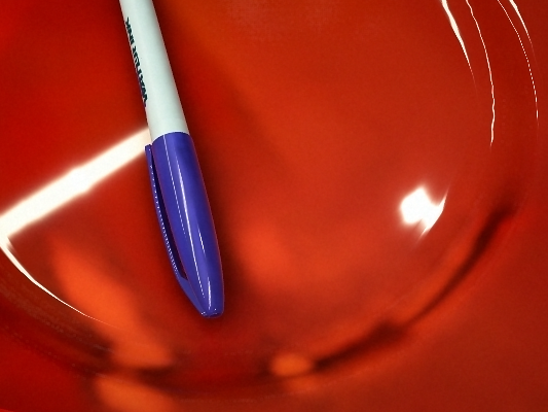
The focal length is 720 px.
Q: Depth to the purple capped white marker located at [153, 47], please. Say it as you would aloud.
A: Twenty-one centimetres
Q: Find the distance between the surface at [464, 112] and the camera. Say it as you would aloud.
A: Twenty-three centimetres
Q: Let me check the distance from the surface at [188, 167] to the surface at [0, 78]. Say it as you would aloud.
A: Seven centimetres
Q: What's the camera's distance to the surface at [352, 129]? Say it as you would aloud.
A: Twenty-two centimetres
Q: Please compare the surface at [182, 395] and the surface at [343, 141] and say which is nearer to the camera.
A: The surface at [182, 395]
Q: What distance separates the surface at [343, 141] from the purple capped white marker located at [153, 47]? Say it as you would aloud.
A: Six centimetres
